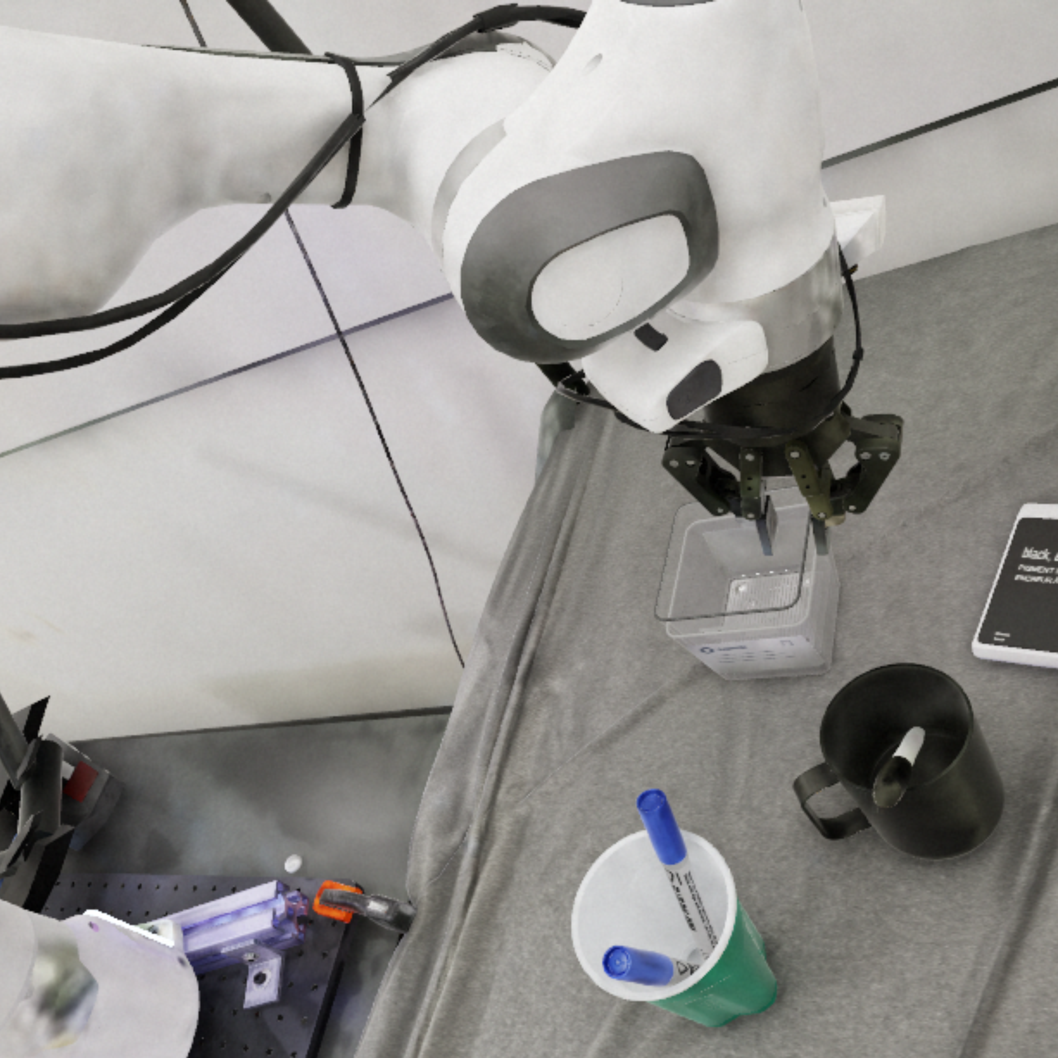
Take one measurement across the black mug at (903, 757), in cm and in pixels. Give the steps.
True span ~ 10.4 cm
Endpoints: (820, 740), (1001, 778)
Span in the image = sqrt((1001 - 820)**2 + (778 - 740)**2) = 185 px
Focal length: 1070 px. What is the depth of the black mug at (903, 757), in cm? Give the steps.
Depth = focal length * true span / span in the image = 1070 * 10.4 / 185 = 60.2 cm
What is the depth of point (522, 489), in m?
1.298
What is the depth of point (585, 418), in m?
1.036
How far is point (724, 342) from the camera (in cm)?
49.9
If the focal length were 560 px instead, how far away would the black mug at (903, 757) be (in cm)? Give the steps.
Depth = focal length * true span / span in the image = 560 * 10.4 / 185 = 31.5 cm
